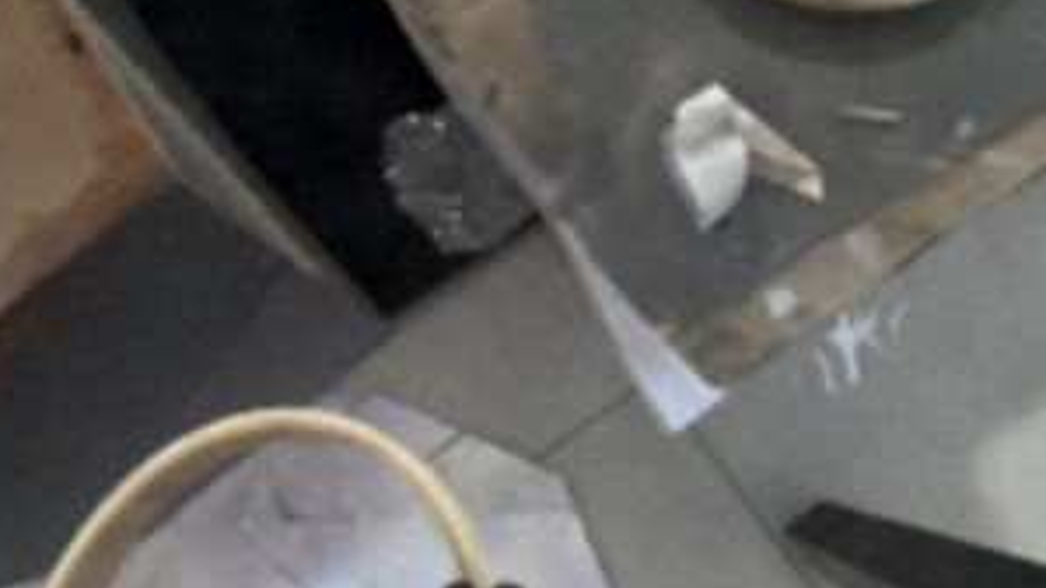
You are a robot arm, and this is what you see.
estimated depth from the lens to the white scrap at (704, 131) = 6.3 inches.
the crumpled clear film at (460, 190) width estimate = 2.1 inches.
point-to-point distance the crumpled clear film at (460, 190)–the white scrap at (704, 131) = 3.0 inches.
